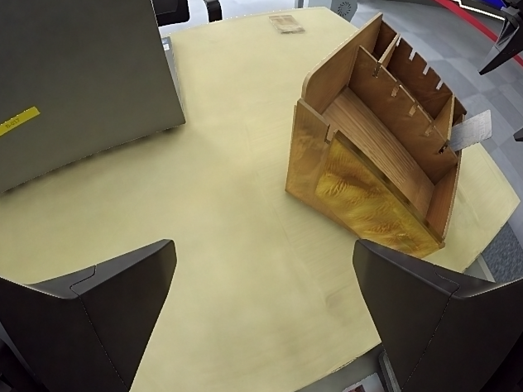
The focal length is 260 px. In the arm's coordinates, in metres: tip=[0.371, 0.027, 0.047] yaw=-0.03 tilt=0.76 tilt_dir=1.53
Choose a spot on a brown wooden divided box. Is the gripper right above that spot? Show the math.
Brown wooden divided box: pixel (359, 165)
Where the gripper would land: (261, 292)
Gap right in the image ≈ 0.065 m
Gap up in the image ≈ 0.069 m
Image right, in the arm's axes = (cos(yaw), sin(yaw)) = (cos(-0.03), sin(-0.03)) = (1.000, -0.030)
Image up, in the arm's axes = (-sin(yaw), cos(yaw)) = (0.030, 1.000)
Move = gap right * image right + gap up * image up = 0.065 * (1.000, -0.030) + 0.069 * (0.030, 1.000) = (0.067, 0.067) m
Goal = tip + move = (0.371, 0.027) + (0.067, 0.067) = (0.438, 0.094) m
Length of the move = sqrt(0.067^2 + 0.067^2) = 0.095 m
Lined up (within 0.02 m)? 0.095 >= 0.02, so no
